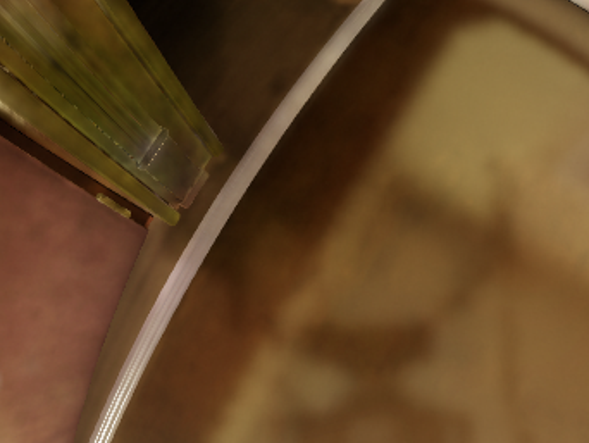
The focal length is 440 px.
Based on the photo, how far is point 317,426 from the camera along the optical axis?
0.550 feet

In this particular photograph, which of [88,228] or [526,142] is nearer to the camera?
[88,228]

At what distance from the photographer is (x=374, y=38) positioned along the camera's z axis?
0.221 m

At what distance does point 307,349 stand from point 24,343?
0.115m

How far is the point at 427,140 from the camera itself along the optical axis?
0.649 ft

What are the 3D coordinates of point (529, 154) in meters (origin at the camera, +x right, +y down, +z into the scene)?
(0.111, -0.035, 0.188)

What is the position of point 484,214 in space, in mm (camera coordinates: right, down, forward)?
(84, -5, 182)

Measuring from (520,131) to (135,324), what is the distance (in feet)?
0.673

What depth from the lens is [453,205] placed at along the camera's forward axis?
0.186 m

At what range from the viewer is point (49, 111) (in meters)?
0.111

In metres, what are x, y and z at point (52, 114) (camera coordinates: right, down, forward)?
(-0.071, -0.032, 0.112)

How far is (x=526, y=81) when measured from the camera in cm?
20.0

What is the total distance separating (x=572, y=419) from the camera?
0.484 ft

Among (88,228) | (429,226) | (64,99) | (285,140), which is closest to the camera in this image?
(64,99)

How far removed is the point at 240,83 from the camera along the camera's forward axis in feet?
0.720

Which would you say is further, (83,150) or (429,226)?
(429,226)

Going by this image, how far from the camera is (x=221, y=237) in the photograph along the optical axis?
0.200 metres

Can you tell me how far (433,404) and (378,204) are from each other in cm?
9.0

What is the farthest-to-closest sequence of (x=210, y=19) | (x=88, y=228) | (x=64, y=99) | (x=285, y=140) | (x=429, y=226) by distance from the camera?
(x=210, y=19) → (x=285, y=140) → (x=429, y=226) → (x=88, y=228) → (x=64, y=99)

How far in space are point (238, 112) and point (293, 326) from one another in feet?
0.351

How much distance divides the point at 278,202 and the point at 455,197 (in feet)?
0.264

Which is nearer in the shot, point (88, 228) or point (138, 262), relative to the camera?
point (88, 228)

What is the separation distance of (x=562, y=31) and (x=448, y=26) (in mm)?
70
